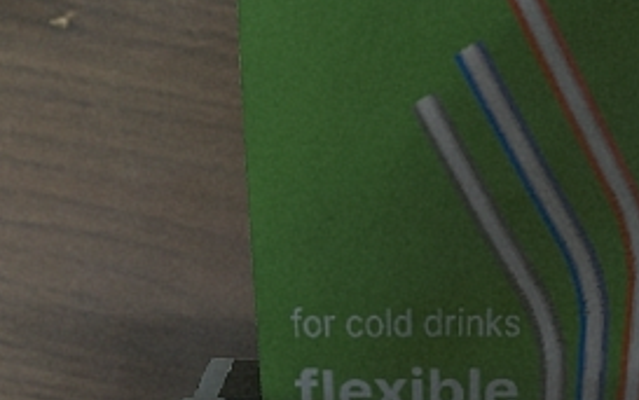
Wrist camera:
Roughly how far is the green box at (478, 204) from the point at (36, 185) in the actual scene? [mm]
About 127 mm.
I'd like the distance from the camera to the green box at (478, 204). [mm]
About 156 mm.
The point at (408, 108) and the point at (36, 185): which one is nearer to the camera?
The point at (408, 108).
